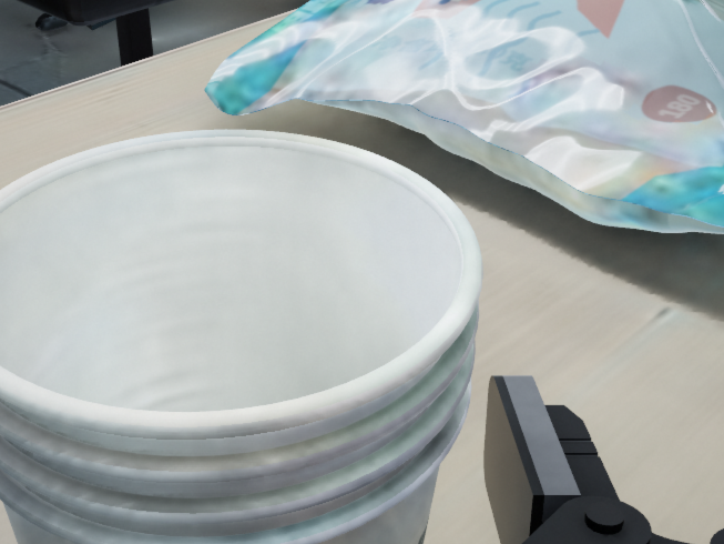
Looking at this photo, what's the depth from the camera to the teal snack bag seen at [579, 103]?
335mm.
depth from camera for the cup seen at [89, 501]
117mm.
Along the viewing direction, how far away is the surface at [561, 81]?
340mm.
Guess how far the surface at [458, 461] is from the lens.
250mm.
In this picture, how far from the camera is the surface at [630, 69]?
339mm.
